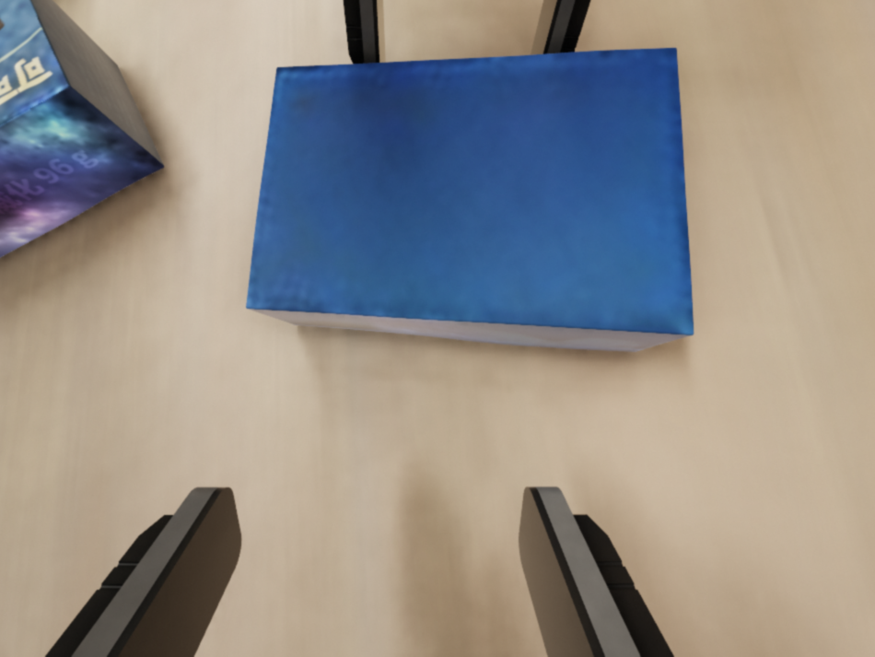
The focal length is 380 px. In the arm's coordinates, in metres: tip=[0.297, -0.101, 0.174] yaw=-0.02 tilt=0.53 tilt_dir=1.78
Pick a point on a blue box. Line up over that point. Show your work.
Blue box: pixel (472, 240)
Where the gripper would land: (419, 451)
Offset right in the picture ≈ 0.023 m
Offset up in the picture ≈ 0.079 m
Picture right, in the arm's axes = (cos(yaw), sin(yaw)) = (cos(-0.02), sin(-0.02)) = (1.000, -0.020)
Picture up, in the arm's axes = (-sin(yaw), cos(yaw)) = (0.020, 1.000)
Move = offset right × picture right + offset up × picture up = 0.023 × (1.000, -0.020) + 0.079 × (0.020, 1.000) = (0.025, 0.079) m
Target = tip + move = (0.297, -0.101) + (0.025, 0.079) = (0.322, -0.022) m
Distance to move = √(0.025² + 0.079²) = 0.083 m
Lined up before moving (within 0.02 m)? 0.083 ≥ 0.02, so no
